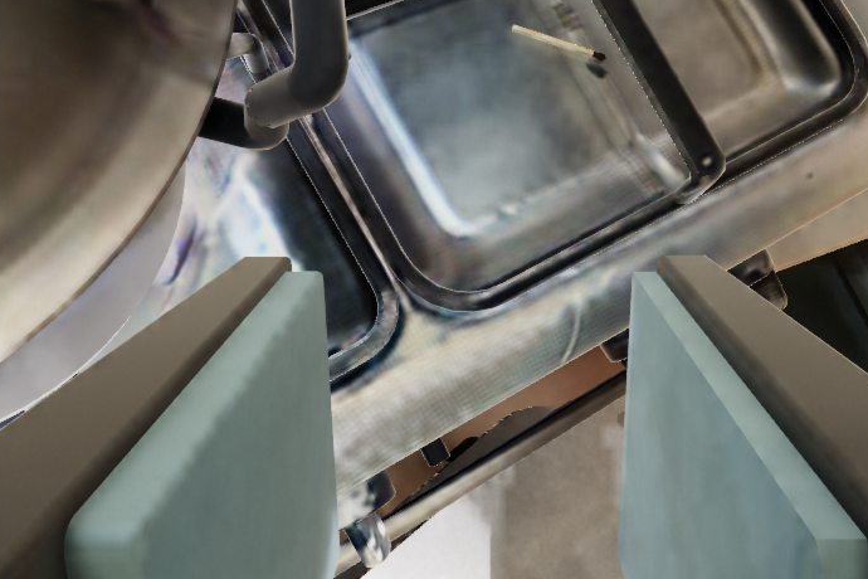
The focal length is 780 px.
Operator: Say the move that gets the fingers lined up with the grate located at (x=686, y=132).
Robot: Right by 7.5cm / up by 0.3cm
Operator: Tell me the sideways offset of the oven door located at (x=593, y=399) relative to the end effector.
Robot: Right by 6.5cm
Operator: Is the gap between the fingertips and pixel (x=693, y=155) smaller than 10cm? Yes or no?
Robot: No
